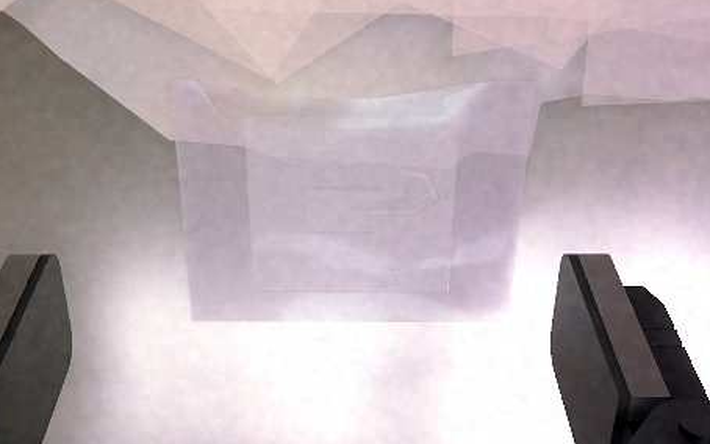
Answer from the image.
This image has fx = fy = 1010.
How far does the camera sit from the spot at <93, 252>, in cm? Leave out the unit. 20.5
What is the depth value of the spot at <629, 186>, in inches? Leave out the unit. 7.8
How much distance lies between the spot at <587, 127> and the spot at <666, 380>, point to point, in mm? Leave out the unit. 66
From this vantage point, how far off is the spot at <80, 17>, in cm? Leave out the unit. 17.7
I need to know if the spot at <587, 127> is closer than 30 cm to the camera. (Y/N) Y
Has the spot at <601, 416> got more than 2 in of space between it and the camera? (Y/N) Y
